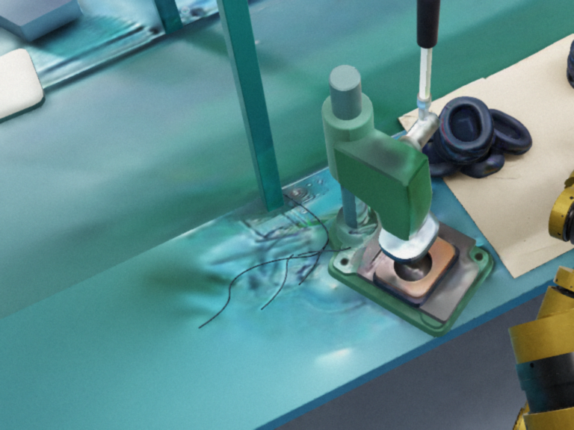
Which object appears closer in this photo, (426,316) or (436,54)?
(426,316)

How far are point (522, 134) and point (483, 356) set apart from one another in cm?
77.1

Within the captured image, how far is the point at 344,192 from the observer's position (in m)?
1.293

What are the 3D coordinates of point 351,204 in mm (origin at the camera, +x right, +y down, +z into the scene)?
(92, -14, 1313)

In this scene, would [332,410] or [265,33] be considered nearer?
[265,33]

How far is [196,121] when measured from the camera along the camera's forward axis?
1.582 metres

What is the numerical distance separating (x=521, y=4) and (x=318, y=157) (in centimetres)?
47.0

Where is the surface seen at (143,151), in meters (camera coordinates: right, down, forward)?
(-0.242, -0.107, 1.562)

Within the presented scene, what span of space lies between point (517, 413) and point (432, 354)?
22.5 cm

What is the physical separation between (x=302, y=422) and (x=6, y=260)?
84.4 cm

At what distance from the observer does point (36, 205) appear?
153.2 cm

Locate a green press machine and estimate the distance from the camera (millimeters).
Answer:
(381, 197), 1172 millimeters

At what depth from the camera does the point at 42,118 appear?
1.621 metres

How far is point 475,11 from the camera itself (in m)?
1.633

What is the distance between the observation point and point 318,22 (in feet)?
5.447

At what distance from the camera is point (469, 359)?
2.086 m

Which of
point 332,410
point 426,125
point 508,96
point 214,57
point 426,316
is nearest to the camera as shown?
point 426,125

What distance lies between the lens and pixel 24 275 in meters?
1.469
